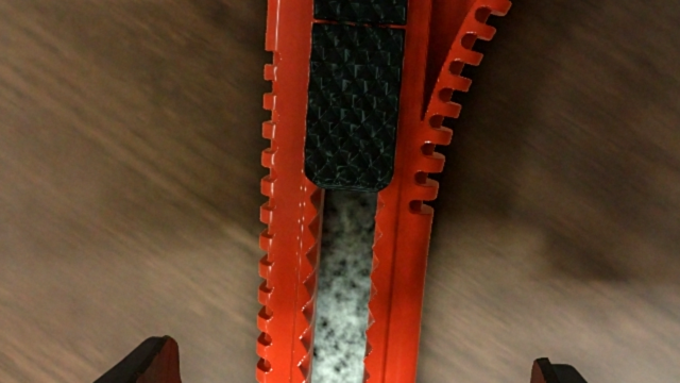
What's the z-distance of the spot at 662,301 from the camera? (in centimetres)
roughly 11.5 cm

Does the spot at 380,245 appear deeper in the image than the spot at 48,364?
nope

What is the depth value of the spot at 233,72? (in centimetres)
roughly 11.8 cm

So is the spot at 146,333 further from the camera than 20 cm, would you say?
nope

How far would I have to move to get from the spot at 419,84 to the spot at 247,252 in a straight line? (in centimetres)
roughly 4.1 cm

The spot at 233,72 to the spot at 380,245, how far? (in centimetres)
roughly 3.7 cm

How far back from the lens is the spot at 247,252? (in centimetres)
roughly 12.3 cm

